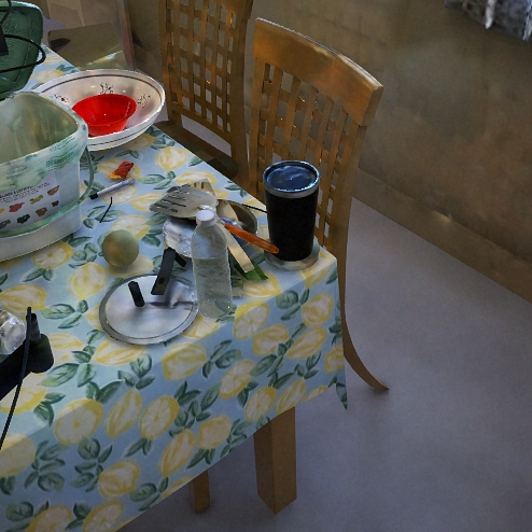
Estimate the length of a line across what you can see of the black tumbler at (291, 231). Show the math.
Actual size ≈ 18.8 cm
Edge pixels: (291, 160), (291, 271)
Size in the image = 271 - 160 = 111 px
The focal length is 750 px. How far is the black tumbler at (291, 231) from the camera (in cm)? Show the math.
Distance = focal length * actual size / size in the image = 750 * 18.8 / 111 = 127.0 cm
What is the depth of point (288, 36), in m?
1.626
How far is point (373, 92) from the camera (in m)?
1.384
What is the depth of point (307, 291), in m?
1.279
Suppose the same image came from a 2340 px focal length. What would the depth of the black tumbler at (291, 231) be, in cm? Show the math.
Distance = focal length * actual size / size in the image = 2340 * 18.8 / 111 = 396.3 cm
